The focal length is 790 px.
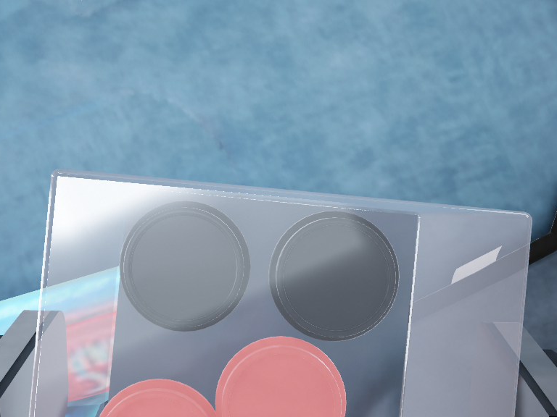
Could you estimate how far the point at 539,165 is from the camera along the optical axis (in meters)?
0.32

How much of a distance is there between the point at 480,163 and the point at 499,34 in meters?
0.05

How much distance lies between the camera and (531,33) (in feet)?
1.04

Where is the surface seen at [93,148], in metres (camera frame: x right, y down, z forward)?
(-0.077, -0.025, 0.324)

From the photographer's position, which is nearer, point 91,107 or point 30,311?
point 30,311

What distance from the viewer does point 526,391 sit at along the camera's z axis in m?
0.12

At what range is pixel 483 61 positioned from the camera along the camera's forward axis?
1.040 feet

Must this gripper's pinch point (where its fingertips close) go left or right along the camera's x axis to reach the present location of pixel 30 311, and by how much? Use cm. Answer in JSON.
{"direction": "left", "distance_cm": 4.3}

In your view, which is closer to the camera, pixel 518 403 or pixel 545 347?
pixel 518 403

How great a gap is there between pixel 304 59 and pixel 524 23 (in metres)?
0.09

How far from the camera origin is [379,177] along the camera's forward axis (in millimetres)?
318

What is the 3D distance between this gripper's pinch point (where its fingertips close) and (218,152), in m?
0.18

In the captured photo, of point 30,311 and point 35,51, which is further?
point 35,51

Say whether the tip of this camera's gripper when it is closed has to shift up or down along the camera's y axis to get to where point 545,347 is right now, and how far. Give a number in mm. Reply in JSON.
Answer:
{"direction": "down", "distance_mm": 26}

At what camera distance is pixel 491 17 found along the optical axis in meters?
0.32

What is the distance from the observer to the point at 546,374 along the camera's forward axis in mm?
123

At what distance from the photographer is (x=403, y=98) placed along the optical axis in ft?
1.04

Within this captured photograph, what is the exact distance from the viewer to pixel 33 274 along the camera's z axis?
324mm

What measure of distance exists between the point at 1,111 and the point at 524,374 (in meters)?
0.26

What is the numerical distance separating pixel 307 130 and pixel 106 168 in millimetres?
84

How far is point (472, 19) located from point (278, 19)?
0.254 feet

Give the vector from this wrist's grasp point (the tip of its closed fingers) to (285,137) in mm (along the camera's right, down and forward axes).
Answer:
(5, -58, 168)

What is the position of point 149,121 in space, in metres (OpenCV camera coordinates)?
(-0.053, -0.036, 0.323)

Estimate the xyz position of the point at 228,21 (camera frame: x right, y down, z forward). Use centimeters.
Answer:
(-2.0, -7.7, 32.2)
